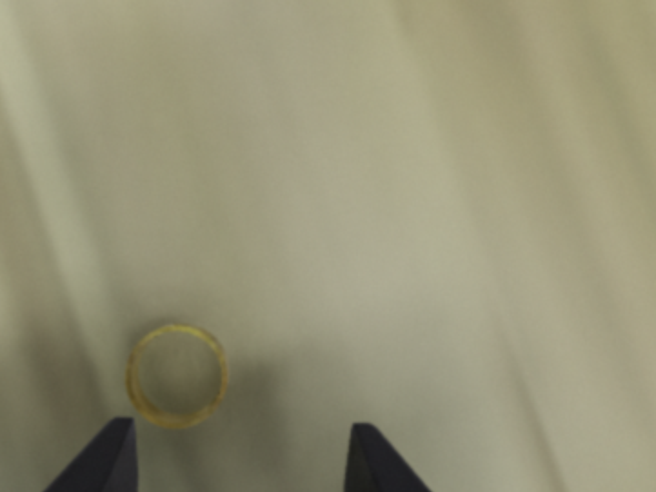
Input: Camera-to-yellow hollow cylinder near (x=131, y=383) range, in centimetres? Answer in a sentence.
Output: Along the camera's viewing axis, the yellow hollow cylinder near (x=131, y=383) is 13.7 centimetres out.
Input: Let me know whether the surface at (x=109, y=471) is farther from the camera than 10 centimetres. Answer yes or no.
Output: no
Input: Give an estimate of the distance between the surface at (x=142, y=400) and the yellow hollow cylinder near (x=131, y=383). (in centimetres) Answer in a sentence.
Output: Between the surface at (x=142, y=400) and the yellow hollow cylinder near (x=131, y=383), the distance is 0.5 centimetres.
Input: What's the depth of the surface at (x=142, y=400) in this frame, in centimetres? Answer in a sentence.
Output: The surface at (x=142, y=400) lies at roughly 14.0 centimetres from the camera.
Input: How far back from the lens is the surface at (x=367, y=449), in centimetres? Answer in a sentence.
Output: The surface at (x=367, y=449) lies at roughly 9.5 centimetres from the camera.
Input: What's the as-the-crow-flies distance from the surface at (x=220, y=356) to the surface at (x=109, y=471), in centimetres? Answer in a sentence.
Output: The surface at (x=109, y=471) lies at a distance from the surface at (x=220, y=356) of about 5.4 centimetres.
